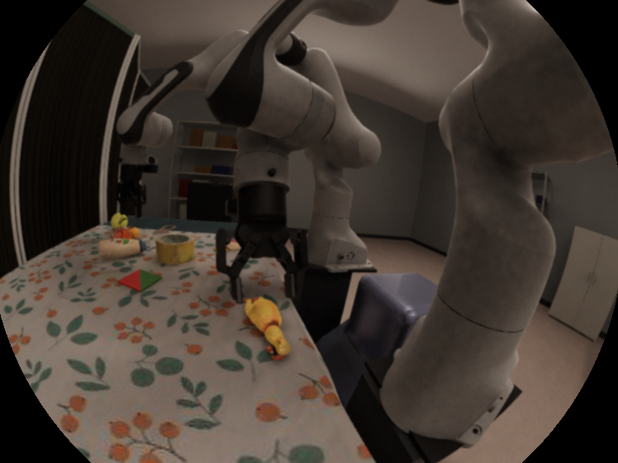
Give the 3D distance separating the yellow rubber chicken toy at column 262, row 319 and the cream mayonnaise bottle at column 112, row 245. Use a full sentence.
The straight-line distance between the yellow rubber chicken toy at column 262, row 319 and the cream mayonnaise bottle at column 112, row 245 is 42.8 cm.
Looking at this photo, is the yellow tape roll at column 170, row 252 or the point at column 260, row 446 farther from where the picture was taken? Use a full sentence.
For the yellow tape roll at column 170, row 252 versus the point at column 260, row 446, the deeper object is the yellow tape roll at column 170, row 252.
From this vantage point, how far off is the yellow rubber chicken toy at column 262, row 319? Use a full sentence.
The camera is separated from the yellow rubber chicken toy at column 262, row 319 by 28.8 cm.
